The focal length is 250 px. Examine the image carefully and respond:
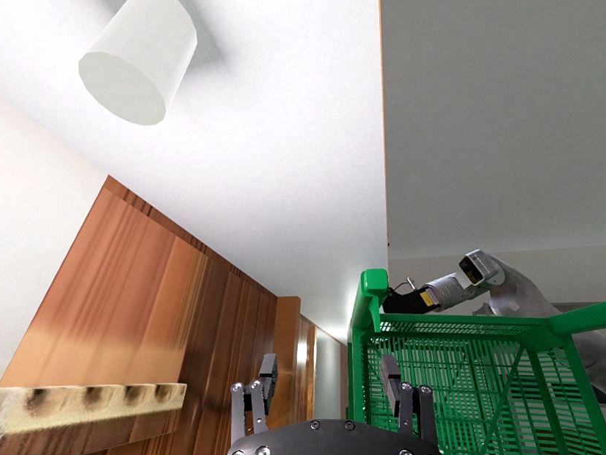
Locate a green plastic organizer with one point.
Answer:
(521, 332)

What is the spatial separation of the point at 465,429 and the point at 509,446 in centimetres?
5.2

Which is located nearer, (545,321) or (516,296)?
(545,321)

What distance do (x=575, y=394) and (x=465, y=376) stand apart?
11.6 cm

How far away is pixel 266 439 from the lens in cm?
10.4

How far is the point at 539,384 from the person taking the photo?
32.1 cm

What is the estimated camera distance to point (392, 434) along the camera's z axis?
0.103 meters

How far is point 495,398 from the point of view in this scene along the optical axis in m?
0.428

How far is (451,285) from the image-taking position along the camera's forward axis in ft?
1.487

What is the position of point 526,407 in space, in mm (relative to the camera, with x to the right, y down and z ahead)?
(303, 247, 309)

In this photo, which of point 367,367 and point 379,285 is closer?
point 379,285

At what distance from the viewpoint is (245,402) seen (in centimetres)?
13.6

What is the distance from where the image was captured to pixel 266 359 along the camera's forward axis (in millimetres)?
158

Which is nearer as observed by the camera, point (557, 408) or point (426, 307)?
point (557, 408)

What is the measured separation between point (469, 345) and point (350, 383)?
228 mm

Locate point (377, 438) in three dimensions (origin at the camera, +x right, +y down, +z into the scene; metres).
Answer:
(0.033, 0.095, 0.102)

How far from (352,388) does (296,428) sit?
1.390 ft

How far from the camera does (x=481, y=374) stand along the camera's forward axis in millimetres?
337
